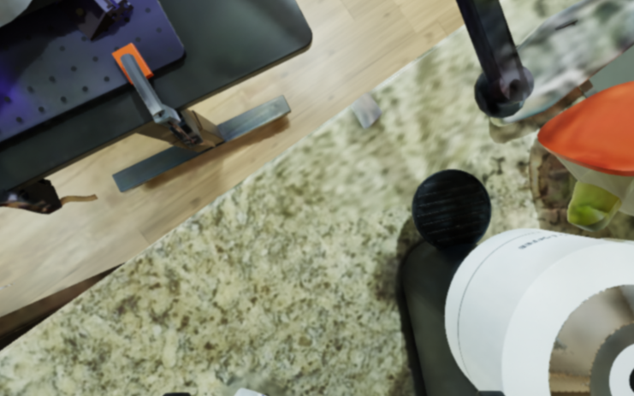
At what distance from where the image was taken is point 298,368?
522mm

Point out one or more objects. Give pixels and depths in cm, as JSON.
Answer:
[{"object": "container", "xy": [583, 213], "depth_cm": 44.6}, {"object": "grey-brown square block", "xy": [364, 110], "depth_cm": 50.1}]

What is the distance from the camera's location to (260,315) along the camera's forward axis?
0.52 metres

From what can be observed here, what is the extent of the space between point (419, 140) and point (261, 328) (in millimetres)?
311

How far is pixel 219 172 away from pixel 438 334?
42.01 inches

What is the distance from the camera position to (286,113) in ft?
4.15

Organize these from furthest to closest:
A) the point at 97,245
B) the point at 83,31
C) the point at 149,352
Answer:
the point at 97,245 → the point at 149,352 → the point at 83,31

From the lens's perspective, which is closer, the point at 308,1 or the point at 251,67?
the point at 251,67

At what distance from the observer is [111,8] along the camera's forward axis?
1.458ft

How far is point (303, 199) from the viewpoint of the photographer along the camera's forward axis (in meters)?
0.52

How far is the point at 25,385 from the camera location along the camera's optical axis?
1.669 ft

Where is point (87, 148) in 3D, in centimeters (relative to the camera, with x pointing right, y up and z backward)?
(-26.0, 5.8, -48.5)

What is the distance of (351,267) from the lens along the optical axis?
1.711ft

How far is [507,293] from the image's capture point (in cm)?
24.2

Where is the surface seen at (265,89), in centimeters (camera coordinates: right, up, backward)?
(-16.7, 36.3, -135.0)

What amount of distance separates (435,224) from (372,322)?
162 millimetres

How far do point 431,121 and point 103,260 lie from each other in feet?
3.92

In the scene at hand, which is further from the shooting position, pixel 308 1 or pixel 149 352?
pixel 308 1
